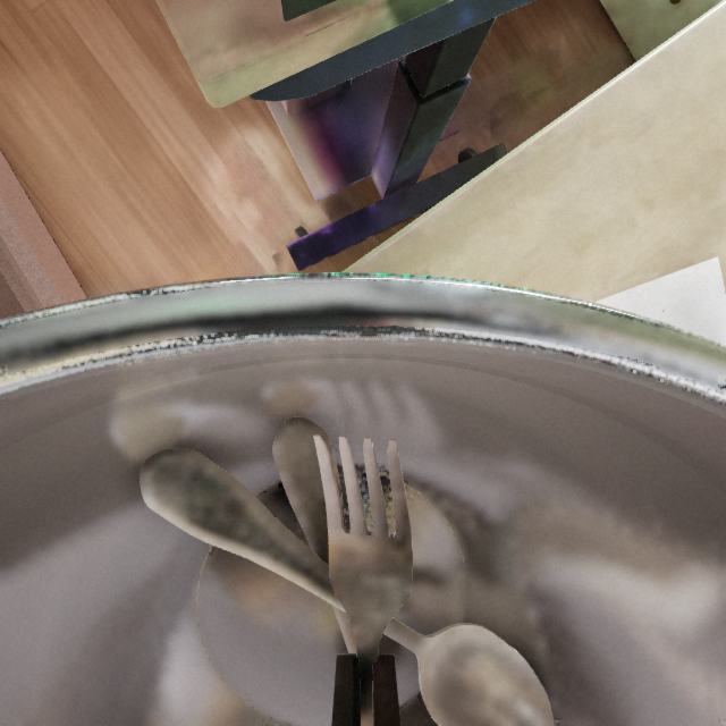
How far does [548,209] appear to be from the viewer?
0.602 feet

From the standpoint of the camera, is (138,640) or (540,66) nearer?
(138,640)

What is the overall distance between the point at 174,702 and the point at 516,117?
139.4cm

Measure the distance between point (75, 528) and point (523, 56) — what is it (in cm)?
148.1

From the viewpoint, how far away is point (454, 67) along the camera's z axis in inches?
21.17

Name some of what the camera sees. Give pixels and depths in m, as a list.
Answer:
- fork (376, 571): 0.116 m

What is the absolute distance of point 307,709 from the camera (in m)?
0.18

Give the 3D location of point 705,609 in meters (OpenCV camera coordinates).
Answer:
(0.100, 0.072, 0.111)

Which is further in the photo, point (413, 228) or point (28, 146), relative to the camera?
point (28, 146)

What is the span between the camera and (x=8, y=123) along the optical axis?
0.99 meters

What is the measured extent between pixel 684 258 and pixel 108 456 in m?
0.26

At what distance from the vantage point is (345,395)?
133mm

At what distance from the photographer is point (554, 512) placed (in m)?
0.15

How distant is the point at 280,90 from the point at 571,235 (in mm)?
251

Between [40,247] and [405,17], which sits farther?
[40,247]

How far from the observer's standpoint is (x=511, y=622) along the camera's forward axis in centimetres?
17.5

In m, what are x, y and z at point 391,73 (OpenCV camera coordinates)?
(0.071, -0.708, 0.927)

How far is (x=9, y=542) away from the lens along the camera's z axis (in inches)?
4.06
